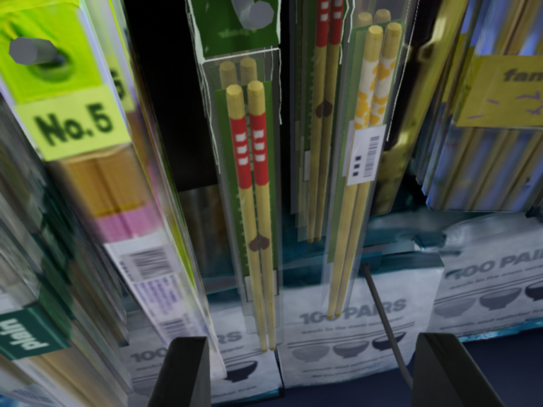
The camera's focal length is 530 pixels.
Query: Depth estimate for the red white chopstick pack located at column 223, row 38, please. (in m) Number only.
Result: 0.155
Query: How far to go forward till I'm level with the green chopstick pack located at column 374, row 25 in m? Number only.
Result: 0.104
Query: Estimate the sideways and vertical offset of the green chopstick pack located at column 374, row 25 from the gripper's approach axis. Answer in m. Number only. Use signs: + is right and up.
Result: [0.028, 0.073]
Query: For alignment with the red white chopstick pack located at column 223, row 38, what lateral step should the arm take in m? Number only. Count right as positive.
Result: -0.022
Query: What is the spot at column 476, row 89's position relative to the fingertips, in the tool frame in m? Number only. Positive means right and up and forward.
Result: [0.114, 0.046, 0.229]
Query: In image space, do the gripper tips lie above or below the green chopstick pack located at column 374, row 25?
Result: below
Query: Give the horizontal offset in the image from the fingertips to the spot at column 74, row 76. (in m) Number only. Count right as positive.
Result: -0.054
